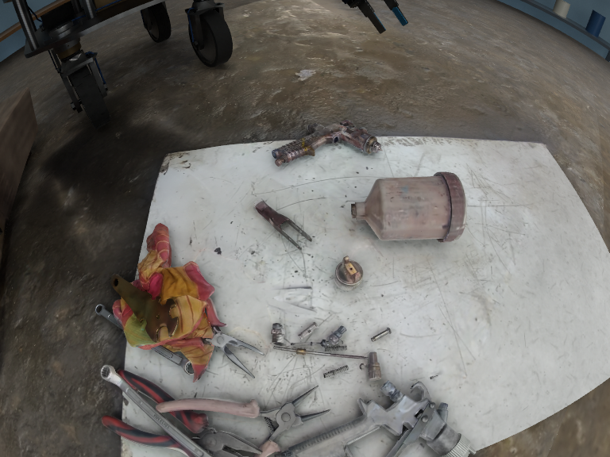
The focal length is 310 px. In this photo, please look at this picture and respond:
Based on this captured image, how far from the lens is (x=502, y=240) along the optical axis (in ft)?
1.39

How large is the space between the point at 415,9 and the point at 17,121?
62.46 inches

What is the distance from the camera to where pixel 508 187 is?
0.49m

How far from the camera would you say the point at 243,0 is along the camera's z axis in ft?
3.94

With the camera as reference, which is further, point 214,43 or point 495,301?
point 214,43

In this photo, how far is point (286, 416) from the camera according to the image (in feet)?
0.94

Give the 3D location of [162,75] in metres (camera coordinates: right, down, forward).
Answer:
(-0.401, -0.430, 0.735)

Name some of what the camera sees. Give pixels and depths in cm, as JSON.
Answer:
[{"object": "small silver needle nose pliers", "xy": [226, 339], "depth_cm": 33.5}, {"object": "silver spray gun", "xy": [340, 437], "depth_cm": 26.4}, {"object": "pink handled pliers", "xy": [283, 418], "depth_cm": 28.4}, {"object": "large silver ring spanner", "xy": [194, 447], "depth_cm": 24.8}, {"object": "spray gun paint cup", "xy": [407, 217], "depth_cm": 36.2}]

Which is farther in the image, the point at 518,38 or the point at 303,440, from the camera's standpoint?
the point at 518,38

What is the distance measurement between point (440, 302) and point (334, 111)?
0.43m

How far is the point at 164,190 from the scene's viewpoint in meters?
0.48

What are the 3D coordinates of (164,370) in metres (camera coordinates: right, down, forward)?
(-0.169, 0.171, 0.318)

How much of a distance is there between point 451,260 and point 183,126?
0.56 meters

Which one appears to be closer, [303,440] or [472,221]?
[303,440]

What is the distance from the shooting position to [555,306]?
0.35 m

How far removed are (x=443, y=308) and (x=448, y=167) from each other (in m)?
0.27

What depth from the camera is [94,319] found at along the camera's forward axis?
13.88 inches

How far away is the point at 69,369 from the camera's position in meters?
0.31
